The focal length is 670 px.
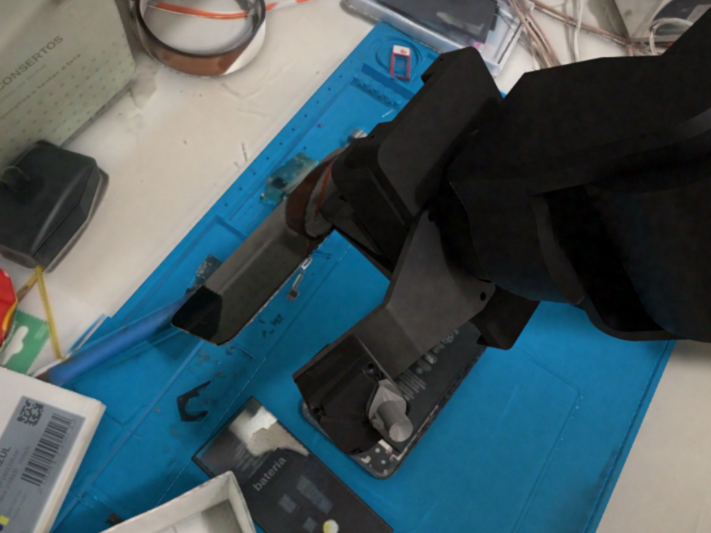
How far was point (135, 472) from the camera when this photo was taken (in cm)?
36.8

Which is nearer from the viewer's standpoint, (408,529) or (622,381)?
(408,529)

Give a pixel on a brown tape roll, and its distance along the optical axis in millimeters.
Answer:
(169, 59), 470 millimeters

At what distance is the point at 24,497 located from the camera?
33.3cm

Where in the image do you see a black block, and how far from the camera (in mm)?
(25, 193), 401 mm

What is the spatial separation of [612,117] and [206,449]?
0.284 metres

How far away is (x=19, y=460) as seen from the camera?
0.339 metres

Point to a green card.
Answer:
(24,355)

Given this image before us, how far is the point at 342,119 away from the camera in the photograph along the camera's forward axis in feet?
1.577

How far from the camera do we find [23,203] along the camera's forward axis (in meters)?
0.399

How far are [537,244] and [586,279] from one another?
23mm

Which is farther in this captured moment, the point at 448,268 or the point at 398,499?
the point at 398,499

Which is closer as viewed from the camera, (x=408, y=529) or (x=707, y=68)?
(x=707, y=68)

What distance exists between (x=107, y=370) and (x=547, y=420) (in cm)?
26.1

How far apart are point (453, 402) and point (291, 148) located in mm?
199

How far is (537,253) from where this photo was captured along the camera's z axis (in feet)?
0.657

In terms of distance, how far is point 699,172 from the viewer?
0.159m

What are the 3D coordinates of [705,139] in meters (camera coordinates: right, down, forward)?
(0.084, -0.030, 0.160)

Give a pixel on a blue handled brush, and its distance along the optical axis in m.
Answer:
[55, 369], 0.367 m

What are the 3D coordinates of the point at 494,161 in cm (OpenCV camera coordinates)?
(4.1, -3.1, 19.7)

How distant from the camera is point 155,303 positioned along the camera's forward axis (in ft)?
1.331
